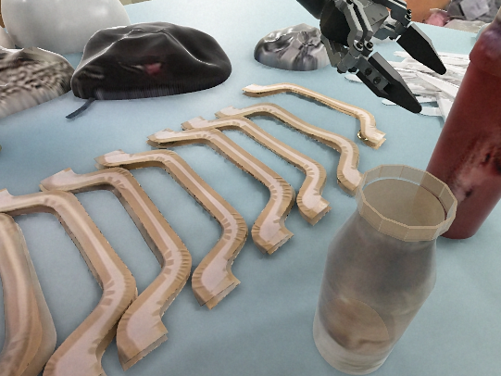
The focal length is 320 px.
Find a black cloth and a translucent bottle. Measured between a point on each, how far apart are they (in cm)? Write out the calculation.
Black cloth: at (171, 66), depth ~ 56.1 cm
Translucent bottle: at (388, 256), depth ~ 15.6 cm
Offset across the image ~ 34.8 cm
Depth offset = 56.1 - 15.6 = 40.5 cm
Total distance = sqrt(offset across the image**2 + depth offset**2) = sqrt(34.8**2 + 40.5**2) = 53.4 cm
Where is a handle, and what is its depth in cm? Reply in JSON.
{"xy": [312, 210], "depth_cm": 35.2}
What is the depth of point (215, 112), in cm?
53.2
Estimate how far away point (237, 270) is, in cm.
30.4
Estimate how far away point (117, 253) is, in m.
0.32
